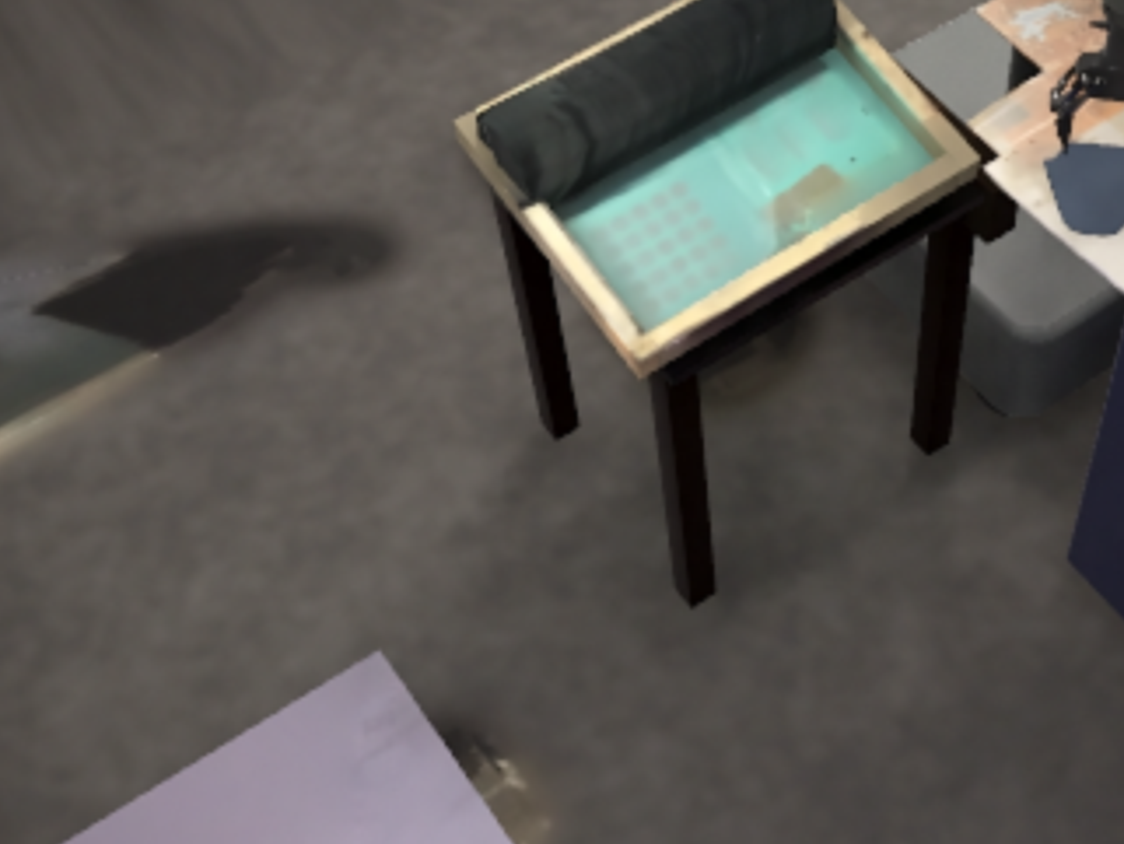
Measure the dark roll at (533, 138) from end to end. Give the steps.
Physical span ≈ 13.6 cm
Endpoints: (509, 94), (566, 199)
Apparent span = √((566 - 509)² + (199 - 94)²) = 119 px
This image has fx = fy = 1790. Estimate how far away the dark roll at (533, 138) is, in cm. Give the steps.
Distance = focal length × physical span / apparent span = 1790 × 13.6 / 119 = 204.6 cm
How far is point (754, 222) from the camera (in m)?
2.127
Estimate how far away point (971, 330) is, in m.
2.644
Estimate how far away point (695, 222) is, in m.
2.123
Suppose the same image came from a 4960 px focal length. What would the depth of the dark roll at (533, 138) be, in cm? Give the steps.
Distance = focal length × physical span / apparent span = 4960 × 13.6 / 119 = 566.9 cm
